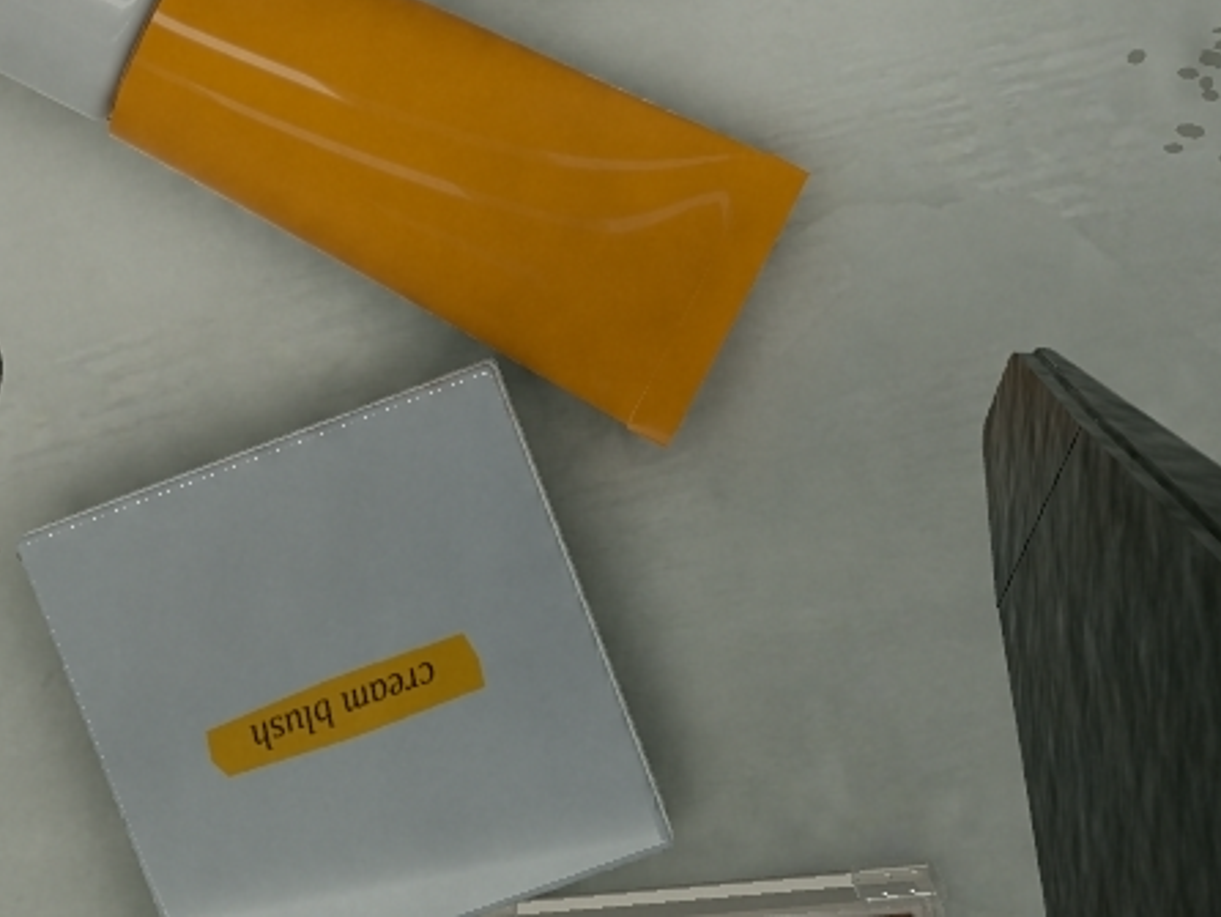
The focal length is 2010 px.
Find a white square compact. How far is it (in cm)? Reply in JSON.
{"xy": [360, 754], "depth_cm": 27.8}
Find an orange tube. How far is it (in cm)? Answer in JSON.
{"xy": [340, 58], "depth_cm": 26.7}
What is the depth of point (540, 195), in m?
0.271
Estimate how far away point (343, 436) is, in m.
0.276
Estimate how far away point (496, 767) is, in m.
0.277
